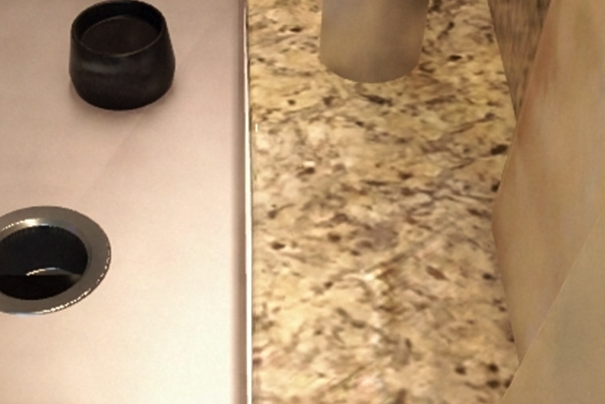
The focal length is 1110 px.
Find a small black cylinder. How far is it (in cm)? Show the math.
Pixel: (113, 56)
Endpoints: (68, 54), (175, 54)
Span in pixels = 175 − 68 = 107 px
True span ≈ 7.0 cm
Depth = focal length × true span / span in pixels = 1110 × 7.0 / 107 = 72.6 cm
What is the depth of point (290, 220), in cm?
46.3
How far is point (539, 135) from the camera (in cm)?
38.4
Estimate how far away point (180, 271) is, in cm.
64.0
